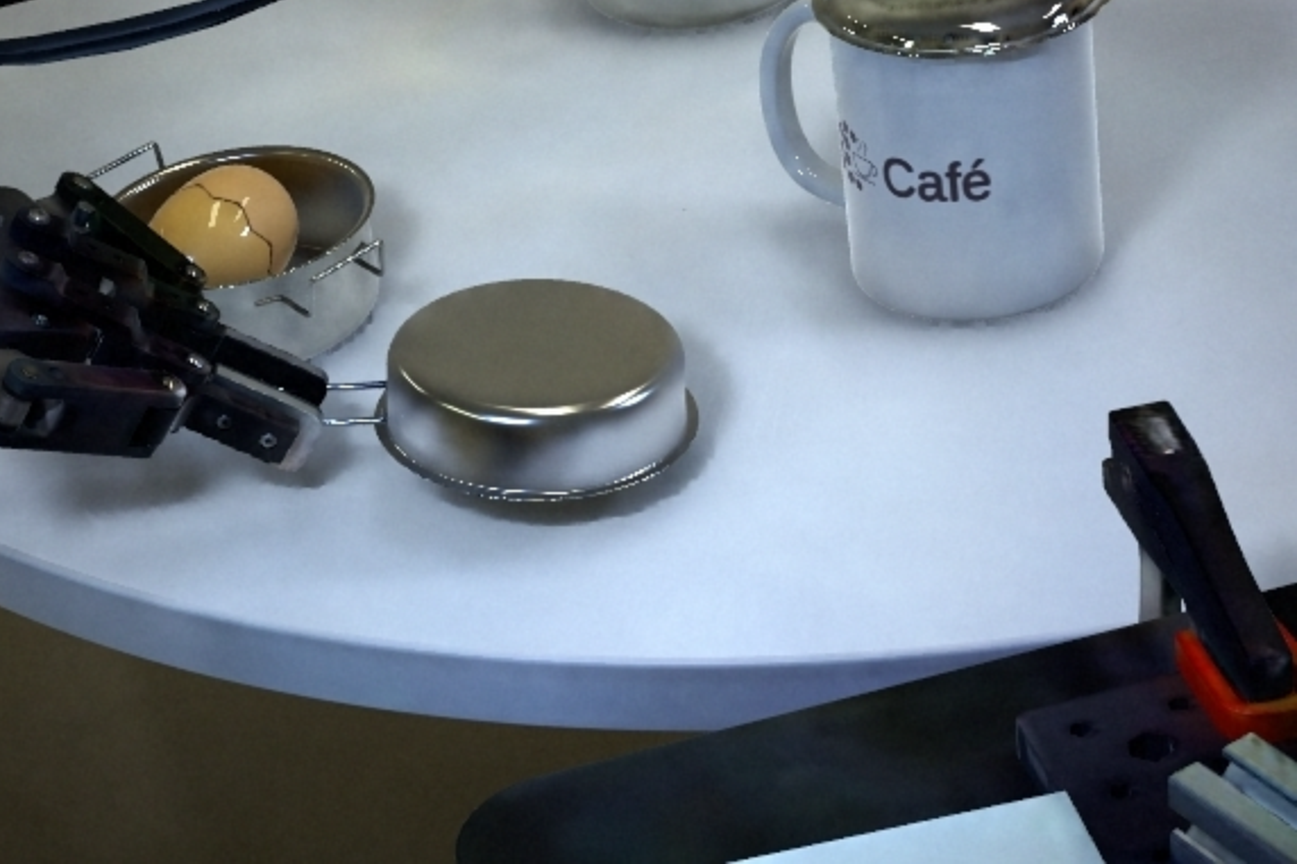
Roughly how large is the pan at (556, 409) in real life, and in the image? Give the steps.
Physical size ≈ 11.4 cm
Opposite edges: (326, 390), (687, 390)
Size in pixels = 687 − 326 = 361 px
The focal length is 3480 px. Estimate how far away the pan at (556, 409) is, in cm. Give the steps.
Depth = focal length × physical size / size in pixels = 3480 × 11.4 / 361 = 109.9 cm
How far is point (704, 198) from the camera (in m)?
1.204
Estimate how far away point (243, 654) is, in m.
1.029
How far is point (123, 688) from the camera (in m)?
2.280
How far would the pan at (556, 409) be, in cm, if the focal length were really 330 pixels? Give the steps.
Depth = focal length × physical size / size in pixels = 330 × 11.4 / 361 = 10.4 cm
